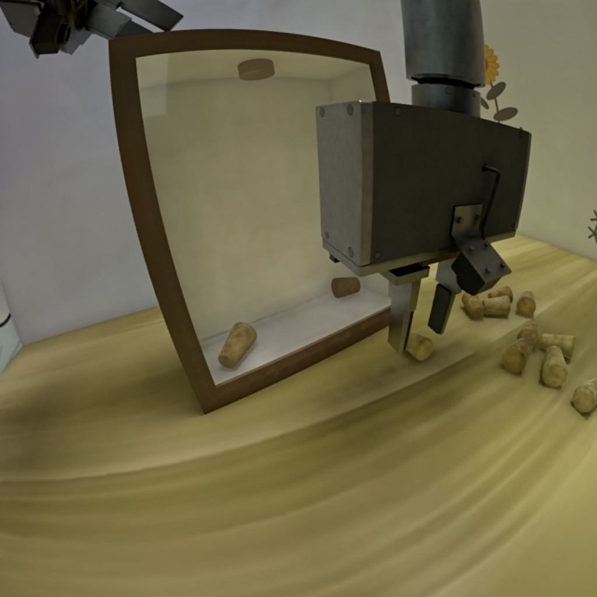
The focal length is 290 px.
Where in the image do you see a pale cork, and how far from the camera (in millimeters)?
(494, 307), 263 millimeters

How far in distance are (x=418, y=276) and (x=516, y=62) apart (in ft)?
2.000

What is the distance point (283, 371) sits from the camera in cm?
23.2

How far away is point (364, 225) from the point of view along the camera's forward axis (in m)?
0.127

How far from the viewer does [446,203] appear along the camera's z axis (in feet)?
0.456

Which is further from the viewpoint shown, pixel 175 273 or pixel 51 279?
pixel 51 279

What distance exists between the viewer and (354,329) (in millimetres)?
261

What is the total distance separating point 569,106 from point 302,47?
1.741ft

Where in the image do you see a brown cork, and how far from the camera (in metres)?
[514, 355], 0.189 metres

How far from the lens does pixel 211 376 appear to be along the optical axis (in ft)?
0.655

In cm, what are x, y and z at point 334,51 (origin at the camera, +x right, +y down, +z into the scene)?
(2.9, -19.7, 17.5)

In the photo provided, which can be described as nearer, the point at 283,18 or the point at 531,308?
the point at 531,308

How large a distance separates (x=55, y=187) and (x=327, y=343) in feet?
1.433

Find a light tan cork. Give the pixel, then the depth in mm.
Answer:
(421, 346), 223 mm

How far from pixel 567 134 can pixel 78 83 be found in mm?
832

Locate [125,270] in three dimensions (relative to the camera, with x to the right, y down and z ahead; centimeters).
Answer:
(-24.9, -4.0, 37.1)

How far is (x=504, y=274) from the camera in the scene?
0.137 meters

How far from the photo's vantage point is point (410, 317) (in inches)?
7.77

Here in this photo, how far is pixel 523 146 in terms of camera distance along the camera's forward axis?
0.140 meters

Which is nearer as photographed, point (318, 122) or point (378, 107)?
point (378, 107)
